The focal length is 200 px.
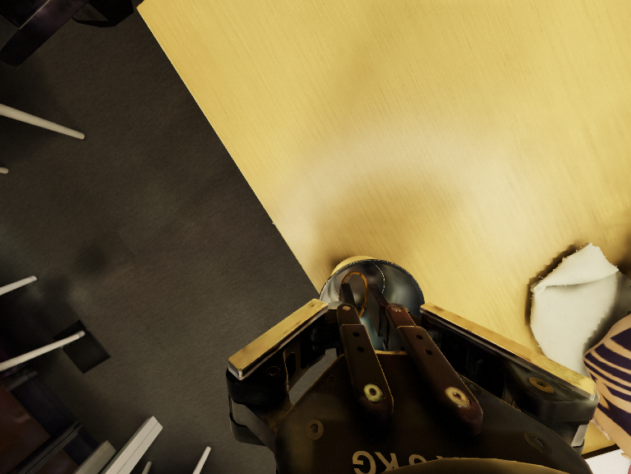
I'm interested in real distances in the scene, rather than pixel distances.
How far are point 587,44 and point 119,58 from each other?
1426mm

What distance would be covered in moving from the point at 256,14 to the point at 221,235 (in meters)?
0.918

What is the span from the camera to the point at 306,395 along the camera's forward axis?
0.222 feet

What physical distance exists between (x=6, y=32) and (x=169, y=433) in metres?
1.808

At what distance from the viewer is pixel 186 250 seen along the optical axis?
98.8cm

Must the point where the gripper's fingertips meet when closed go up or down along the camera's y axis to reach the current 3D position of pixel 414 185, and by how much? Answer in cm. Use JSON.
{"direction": "up", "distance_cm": 9.6}

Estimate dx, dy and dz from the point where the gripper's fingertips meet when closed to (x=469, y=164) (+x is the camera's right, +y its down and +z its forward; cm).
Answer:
(10.2, -11.3, 1.2)

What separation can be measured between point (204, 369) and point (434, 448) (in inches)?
55.50

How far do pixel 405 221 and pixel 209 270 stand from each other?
103.9 cm

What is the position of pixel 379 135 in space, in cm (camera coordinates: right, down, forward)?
(5.7, -9.1, 17.6)

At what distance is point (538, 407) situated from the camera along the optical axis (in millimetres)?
65

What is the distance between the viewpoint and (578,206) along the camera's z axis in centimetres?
17.7

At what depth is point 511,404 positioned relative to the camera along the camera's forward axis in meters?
0.074

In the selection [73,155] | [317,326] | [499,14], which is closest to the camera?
[317,326]

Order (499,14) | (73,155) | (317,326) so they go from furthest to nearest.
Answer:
(73,155)
(499,14)
(317,326)

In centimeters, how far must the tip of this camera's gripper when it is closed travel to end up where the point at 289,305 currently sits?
91.2

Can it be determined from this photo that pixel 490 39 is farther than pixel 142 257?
No

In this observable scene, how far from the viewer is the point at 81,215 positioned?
0.987 meters

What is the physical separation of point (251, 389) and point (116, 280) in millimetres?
1424

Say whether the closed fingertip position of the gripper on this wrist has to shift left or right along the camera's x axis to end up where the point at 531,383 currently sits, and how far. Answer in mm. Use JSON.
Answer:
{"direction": "right", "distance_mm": 40}

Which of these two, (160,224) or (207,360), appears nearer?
(160,224)

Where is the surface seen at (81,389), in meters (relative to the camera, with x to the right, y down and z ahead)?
(-1.393, 0.908, 1.170)

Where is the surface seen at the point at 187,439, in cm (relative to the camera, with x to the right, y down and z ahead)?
(-77.4, 122.7, 118.9)

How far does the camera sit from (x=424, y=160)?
0.582ft

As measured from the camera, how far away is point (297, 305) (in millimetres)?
1005

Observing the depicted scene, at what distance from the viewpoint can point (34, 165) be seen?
95.8cm

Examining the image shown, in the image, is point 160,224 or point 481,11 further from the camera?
point 160,224
